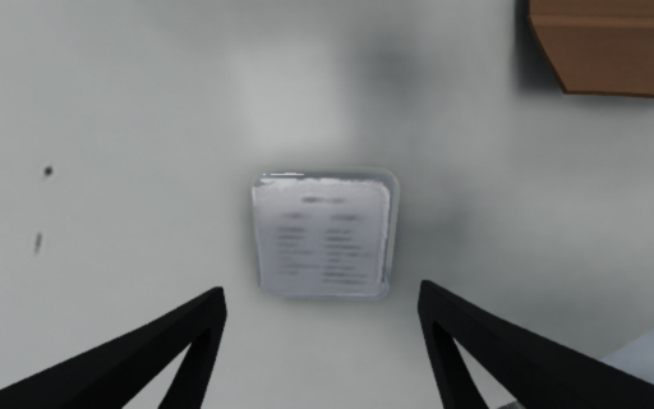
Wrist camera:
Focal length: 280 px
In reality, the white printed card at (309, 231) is six centimetres wide.
